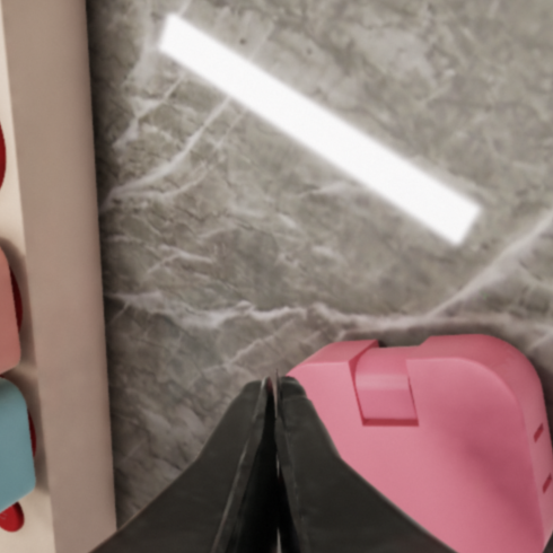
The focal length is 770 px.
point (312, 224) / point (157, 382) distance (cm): 8.2
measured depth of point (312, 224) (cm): 19.8
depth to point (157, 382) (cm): 24.6
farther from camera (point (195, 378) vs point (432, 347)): point (195, 378)
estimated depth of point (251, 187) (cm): 20.6
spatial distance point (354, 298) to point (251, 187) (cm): 4.0
